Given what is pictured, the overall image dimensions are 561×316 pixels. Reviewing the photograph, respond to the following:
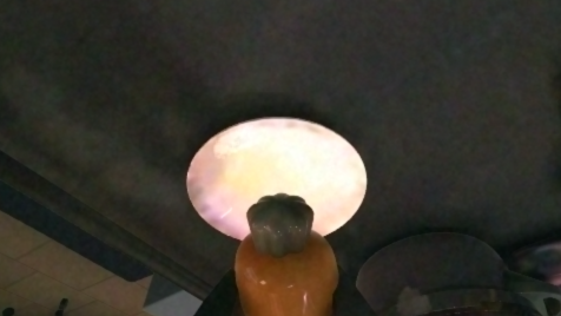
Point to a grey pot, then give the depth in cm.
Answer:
[420, 282], 20.3 cm

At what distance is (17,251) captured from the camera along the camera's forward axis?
5.135 feet

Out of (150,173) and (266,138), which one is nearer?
(266,138)

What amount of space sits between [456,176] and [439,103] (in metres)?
0.06

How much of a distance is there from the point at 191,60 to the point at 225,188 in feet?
0.25

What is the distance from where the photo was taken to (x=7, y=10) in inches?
5.57

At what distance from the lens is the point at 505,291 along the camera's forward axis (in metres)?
0.19

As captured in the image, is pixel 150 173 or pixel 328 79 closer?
pixel 328 79

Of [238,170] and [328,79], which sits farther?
[238,170]

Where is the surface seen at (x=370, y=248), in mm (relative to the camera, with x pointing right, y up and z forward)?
(67, -67, 249)

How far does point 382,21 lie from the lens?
0.14m

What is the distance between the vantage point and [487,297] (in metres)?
0.19

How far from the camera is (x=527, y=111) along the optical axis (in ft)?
0.56

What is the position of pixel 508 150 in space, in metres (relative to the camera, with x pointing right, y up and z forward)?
(0.128, 0.004, 0.189)

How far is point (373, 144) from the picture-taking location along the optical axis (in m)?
0.19

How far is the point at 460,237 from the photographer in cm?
22.3

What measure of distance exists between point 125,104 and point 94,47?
30 millimetres

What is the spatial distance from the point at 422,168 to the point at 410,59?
0.07 m
